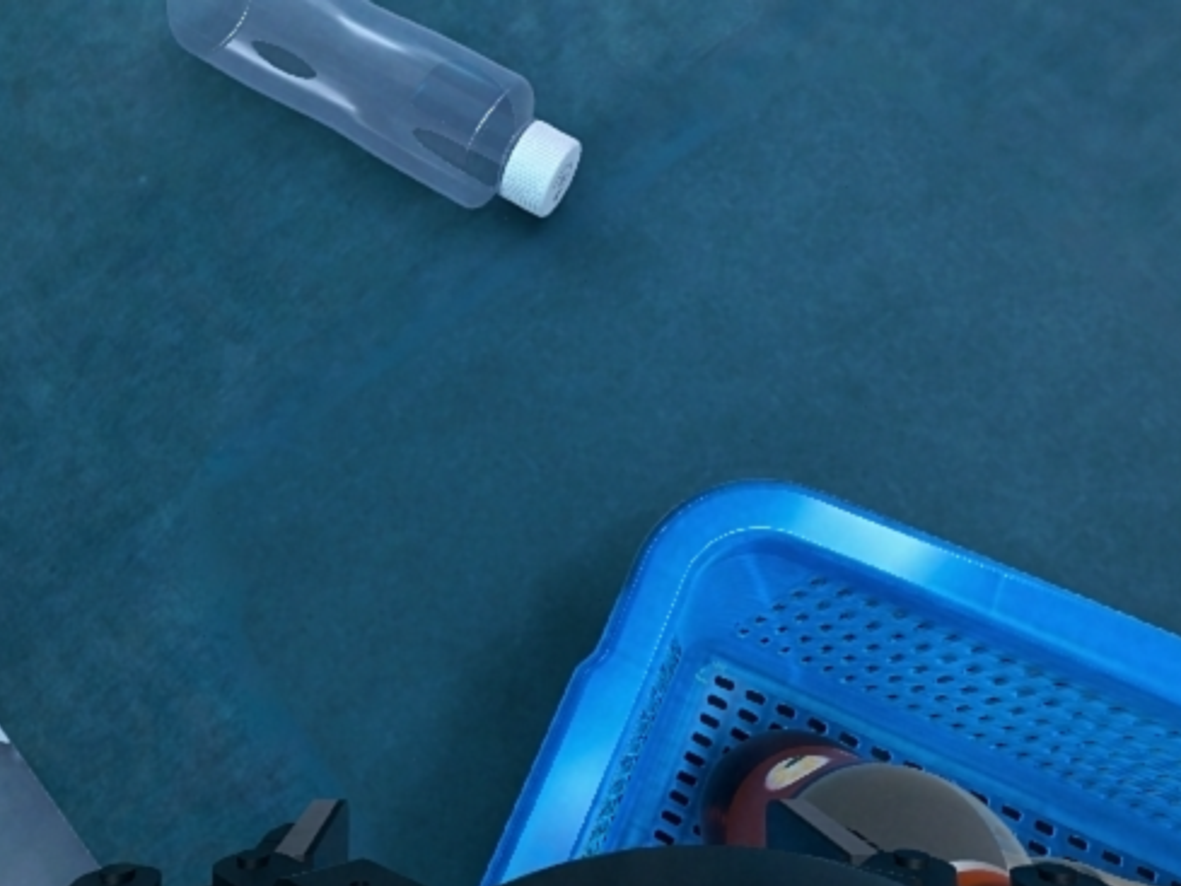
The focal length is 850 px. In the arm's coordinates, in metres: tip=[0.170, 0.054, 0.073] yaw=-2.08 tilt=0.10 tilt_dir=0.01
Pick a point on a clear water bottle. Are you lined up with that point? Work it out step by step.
Clear water bottle: at (336, 63)
Spot straight below the gripper: (550, 808)
Offset right in the image ≈ -0.077 m
Offset up in the image ≈ 0.258 m
Image right, in the arm's axes = (cos(yaw), sin(yaw)) = (cos(-2.08), sin(-2.08)) = (-0.487, -0.873)
Image up, in the arm's axes = (-sin(yaw), cos(yaw)) = (0.873, -0.487)
Move = offset right · image right + offset up · image up = -0.077 · (-0.487, -0.873) + 0.258 · (0.873, -0.487) = (0.263, -0.058) m
Goal = tip + move = (0.170, 0.054) + (0.263, -0.058) = (0.433, -0.004) m
Length of the move = √(0.263² + (-0.058)²) = 0.269 m
Lined up (within 0.02 m)? 0.269 ≥ 0.02, so no
